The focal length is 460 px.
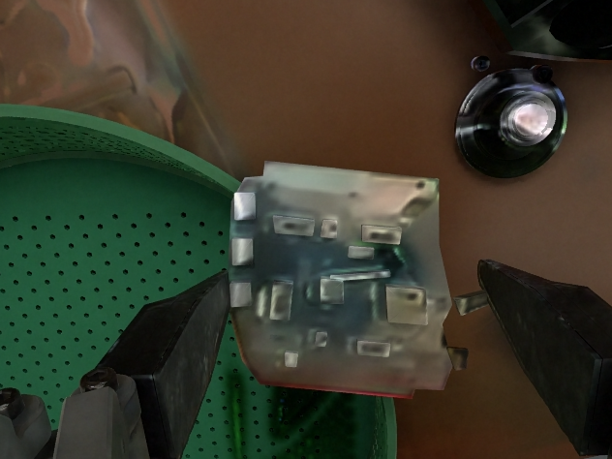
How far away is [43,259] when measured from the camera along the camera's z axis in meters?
0.22

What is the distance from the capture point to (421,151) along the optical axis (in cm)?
19.1

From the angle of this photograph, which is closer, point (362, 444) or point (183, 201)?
point (183, 201)

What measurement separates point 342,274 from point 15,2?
17.3 centimetres

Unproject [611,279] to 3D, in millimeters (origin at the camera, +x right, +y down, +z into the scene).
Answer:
(138, 22, 203)

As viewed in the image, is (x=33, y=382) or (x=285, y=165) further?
(x=33, y=382)

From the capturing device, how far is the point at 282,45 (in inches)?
7.19

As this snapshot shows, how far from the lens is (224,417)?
0.24m

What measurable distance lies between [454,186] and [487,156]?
0.71 inches

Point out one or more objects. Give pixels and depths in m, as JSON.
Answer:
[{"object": "small tweeter", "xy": [526, 114], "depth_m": 0.171}]

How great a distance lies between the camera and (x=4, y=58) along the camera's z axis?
0.633 ft

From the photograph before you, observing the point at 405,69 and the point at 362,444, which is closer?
the point at 405,69

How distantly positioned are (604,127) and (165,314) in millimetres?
183

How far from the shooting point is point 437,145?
0.624ft

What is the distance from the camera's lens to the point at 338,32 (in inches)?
7.07

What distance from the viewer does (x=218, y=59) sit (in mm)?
186

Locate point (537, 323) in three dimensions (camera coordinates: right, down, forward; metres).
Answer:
(0.049, 0.020, 0.095)

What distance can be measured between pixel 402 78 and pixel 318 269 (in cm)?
9.6
